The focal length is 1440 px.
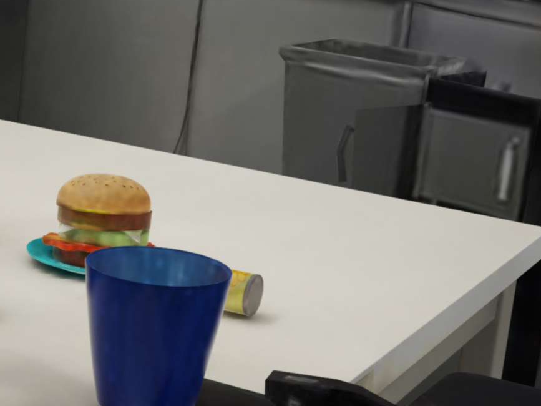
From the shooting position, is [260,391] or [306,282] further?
[306,282]

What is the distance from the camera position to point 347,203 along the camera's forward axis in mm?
1364

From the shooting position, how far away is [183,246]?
3.717 ft

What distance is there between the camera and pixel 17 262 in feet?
3.39

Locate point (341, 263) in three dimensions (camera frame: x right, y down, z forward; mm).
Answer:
(56, 48, 1140)

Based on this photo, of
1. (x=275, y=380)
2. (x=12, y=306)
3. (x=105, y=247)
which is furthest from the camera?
(x=105, y=247)

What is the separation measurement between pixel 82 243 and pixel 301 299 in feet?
0.52

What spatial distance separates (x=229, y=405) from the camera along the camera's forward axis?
2.620 feet

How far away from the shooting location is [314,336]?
0.94 meters

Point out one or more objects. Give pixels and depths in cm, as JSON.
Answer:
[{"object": "blue cup", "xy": [141, 353], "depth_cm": 73.7}, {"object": "toy hamburger", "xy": [103, 195], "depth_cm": 100.7}, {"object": "toy burger patty", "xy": [87, 222], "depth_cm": 100.7}]

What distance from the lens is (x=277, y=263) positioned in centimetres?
111.6

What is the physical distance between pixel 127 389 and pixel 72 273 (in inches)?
11.27

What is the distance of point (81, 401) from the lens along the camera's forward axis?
30.60 inches

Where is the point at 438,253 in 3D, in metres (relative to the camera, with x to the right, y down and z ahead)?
(0.141, 0.043, 1.210)

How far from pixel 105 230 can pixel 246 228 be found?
0.749 feet

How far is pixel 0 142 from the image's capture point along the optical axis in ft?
4.79

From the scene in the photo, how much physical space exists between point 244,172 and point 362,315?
0.47 m
